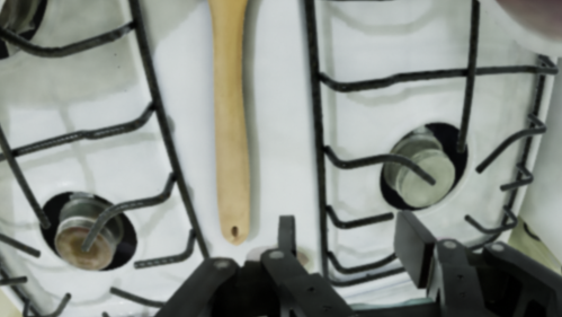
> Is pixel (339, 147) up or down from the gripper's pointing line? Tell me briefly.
Go up.
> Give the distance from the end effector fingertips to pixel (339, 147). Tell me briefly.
Right now, pixel (339, 147) is 14.2 centimetres from the gripper tips.
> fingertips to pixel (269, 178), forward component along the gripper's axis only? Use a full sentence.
Projected onto the approach axis, the distance from the fingertips to pixel (269, 178) comes to 10.9 centimetres.
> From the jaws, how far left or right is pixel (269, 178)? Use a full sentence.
Compared with the fingertips, pixel (269, 178) sits off to the side by 3.8 centimetres left.
